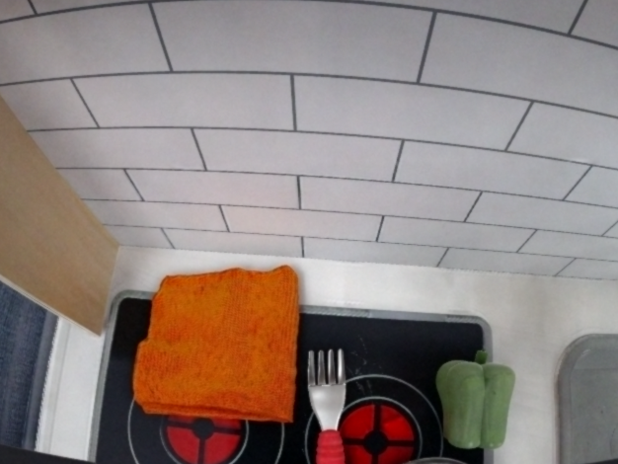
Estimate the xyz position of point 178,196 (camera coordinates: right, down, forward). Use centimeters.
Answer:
(-7.9, -2.2, 27.5)

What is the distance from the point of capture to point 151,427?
0.940 ft

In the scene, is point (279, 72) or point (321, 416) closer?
point (279, 72)

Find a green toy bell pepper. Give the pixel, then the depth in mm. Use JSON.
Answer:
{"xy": [475, 403], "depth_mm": 249}

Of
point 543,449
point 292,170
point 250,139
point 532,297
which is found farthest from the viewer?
point 532,297

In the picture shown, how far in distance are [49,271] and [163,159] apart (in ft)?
0.326

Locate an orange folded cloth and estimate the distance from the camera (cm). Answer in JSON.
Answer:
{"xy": [242, 349], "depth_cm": 30.2}

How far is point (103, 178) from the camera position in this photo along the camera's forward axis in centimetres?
26.0

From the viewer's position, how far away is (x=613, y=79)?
0.501 feet

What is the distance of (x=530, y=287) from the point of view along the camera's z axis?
330mm

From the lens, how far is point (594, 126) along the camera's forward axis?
0.180 m

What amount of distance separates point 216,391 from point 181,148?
15.6 centimetres

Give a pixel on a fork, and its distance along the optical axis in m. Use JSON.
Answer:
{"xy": [332, 452], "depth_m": 0.268}

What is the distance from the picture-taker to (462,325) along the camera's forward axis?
0.315 meters

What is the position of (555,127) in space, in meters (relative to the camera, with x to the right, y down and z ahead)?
(0.108, -0.048, 0.186)

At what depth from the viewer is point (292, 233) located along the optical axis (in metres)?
0.308

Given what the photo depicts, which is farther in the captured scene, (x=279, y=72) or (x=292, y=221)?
(x=292, y=221)

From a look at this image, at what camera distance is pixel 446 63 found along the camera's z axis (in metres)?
0.164

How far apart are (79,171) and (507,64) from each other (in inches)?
9.10

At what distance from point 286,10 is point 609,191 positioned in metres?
0.194
